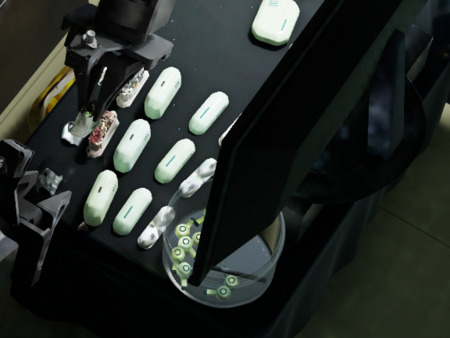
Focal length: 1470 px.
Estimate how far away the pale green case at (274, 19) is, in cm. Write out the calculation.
Physical size ≈ 4.5 cm
Endpoints: (257, 12), (293, 27)
Size in pixels = √((293 - 257)² + (27 - 12)²) = 39 px
Distance from the camera = focal length × physical size / size in pixels = 1470 × 4.5 / 39 = 169.6 cm
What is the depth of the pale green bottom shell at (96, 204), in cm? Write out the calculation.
Physical size ≈ 6.2 cm
Endpoints: (88, 224), (112, 171)
Size in pixels = √((112 - 88)² + (224 - 171)²) = 58 px
Distance from the camera = focal length × physical size / size in pixels = 1470 × 6.2 / 58 = 157.1 cm
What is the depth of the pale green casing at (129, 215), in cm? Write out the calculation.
Physical size ≈ 5.9 cm
Endpoints: (117, 233), (147, 189)
Size in pixels = √((147 - 117)² + (233 - 189)²) = 53 px
Distance from the camera = focal length × physical size / size in pixels = 1470 × 5.9 / 53 = 163.6 cm
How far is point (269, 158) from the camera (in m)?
1.203
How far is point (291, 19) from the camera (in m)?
1.669
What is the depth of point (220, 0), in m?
1.705
